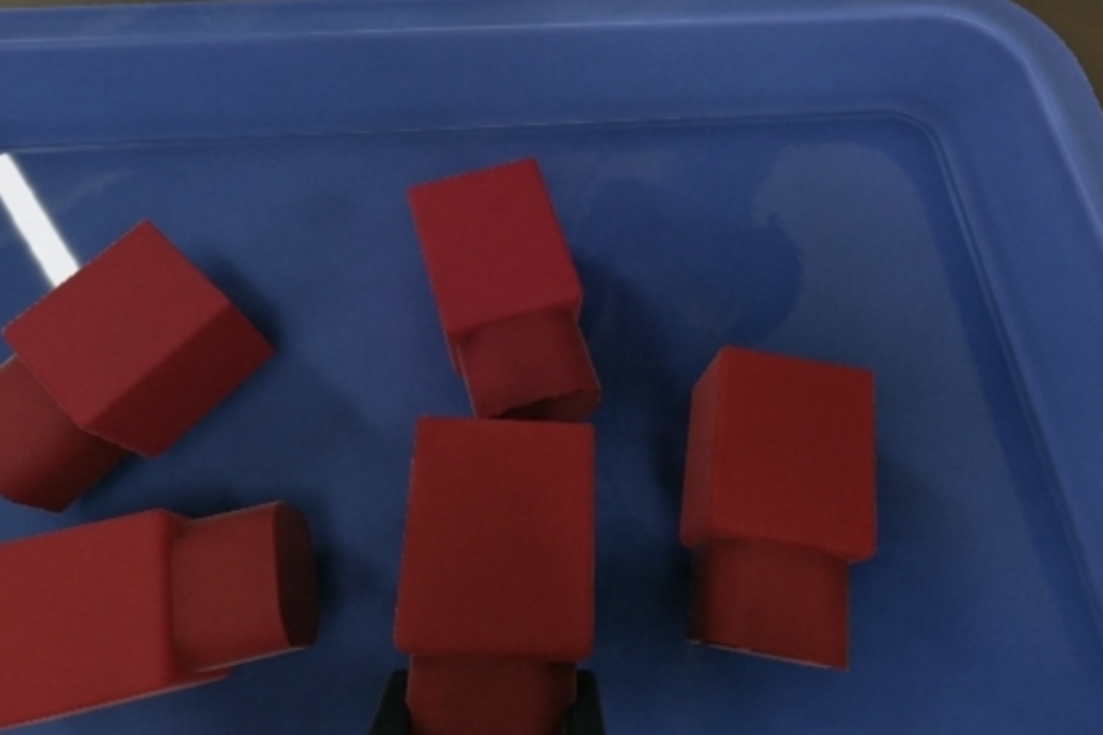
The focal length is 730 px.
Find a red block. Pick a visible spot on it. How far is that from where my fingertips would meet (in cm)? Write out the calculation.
Where the fingertips would meet: pixel (492, 720), depth ≈ 13.1 cm
Red block: pixel (507, 696), depth ≈ 11.3 cm
Forward = object depth − fingertip depth = 11.3 − 13.1 = -1.8 cm
Right of the fingertips ≈ 0.3 cm
Down from the fingertips ≈ -1.4 cm
Straight-line distance = √(forward² + right² + down²) = √((-1.8)² + 0.3² + (-1.4)²) = 2.3 cm
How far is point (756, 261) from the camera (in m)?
0.198
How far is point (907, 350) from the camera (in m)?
0.188
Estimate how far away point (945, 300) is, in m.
0.194
